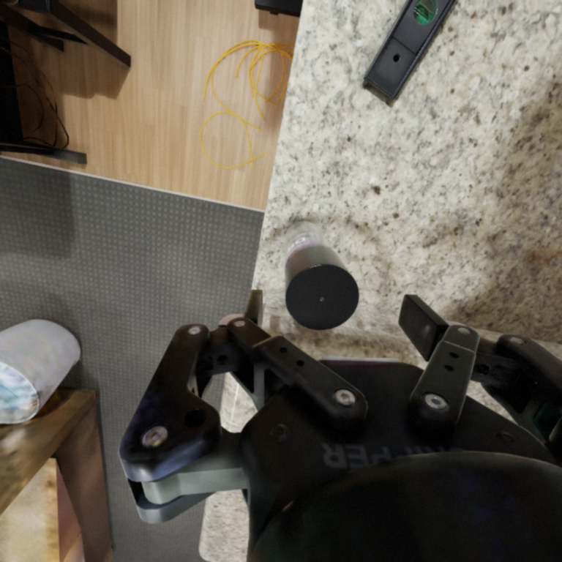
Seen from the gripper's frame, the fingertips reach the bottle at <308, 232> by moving 0 inches left, 1 inch up and 4 inches forward.
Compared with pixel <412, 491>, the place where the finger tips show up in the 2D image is higher.
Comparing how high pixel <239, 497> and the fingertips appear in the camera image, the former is lower.
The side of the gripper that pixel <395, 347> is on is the right.
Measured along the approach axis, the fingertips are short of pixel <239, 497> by 2 inches.
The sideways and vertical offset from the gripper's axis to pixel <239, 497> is 4 inches left and 13 inches down.
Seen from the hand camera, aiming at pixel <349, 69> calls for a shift up.
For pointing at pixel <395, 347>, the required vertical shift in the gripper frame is down.
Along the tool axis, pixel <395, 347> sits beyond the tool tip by 3 inches.
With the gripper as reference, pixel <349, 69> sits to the right.
